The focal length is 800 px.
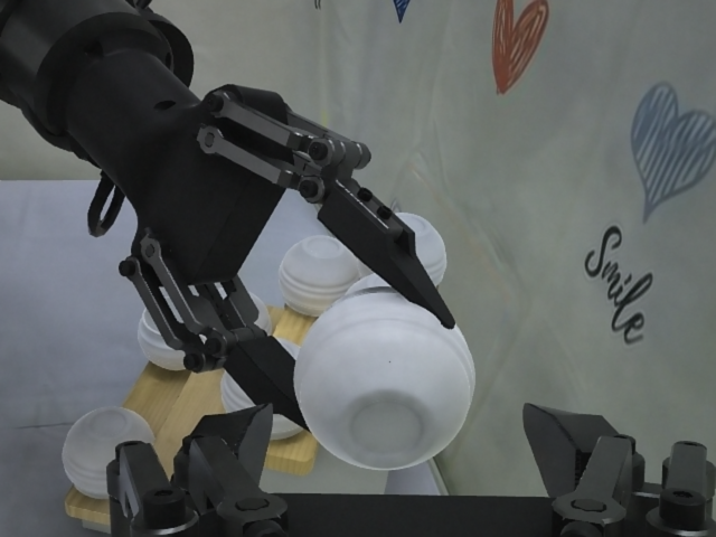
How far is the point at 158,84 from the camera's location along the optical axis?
31.4 centimetres

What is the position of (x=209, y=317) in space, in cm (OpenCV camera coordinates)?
(-5.7, 1.9, 30.3)

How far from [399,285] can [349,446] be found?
0.05 meters

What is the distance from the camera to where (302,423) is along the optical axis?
285mm

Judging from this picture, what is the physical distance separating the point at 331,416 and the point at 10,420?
493 millimetres

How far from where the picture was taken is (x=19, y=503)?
58.1 cm

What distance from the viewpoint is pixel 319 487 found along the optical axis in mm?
506

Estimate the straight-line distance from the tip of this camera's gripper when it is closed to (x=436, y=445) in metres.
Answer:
0.03

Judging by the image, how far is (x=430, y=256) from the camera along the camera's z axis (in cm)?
51.5

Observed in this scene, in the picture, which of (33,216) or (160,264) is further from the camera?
(33,216)

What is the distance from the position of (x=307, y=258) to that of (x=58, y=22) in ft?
0.93

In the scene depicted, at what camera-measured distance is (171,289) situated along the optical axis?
30.3 centimetres

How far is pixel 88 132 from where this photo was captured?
0.32m

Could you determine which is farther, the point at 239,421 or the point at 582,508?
the point at 239,421

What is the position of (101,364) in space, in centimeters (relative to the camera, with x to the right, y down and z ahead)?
(-23.2, 8.6, 71.8)

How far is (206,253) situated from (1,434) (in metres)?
0.43

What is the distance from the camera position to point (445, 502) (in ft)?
0.46

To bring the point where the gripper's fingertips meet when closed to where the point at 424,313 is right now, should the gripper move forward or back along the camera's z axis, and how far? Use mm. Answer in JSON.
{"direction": "forward", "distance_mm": 21}

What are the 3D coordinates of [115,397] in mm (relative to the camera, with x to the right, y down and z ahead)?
(-209, 111, 685)

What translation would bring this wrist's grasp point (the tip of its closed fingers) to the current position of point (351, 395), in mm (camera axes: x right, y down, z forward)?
(-13, -4, 7)

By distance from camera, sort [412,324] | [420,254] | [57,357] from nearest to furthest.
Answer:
[412,324]
[420,254]
[57,357]

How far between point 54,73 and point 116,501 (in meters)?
0.21

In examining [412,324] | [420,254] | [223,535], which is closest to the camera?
[223,535]

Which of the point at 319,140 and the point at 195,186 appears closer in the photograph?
the point at 319,140

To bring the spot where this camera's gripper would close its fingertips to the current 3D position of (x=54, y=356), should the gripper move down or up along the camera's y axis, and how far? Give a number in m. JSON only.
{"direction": "down", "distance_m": 0.037}

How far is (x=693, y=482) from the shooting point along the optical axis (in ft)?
0.43
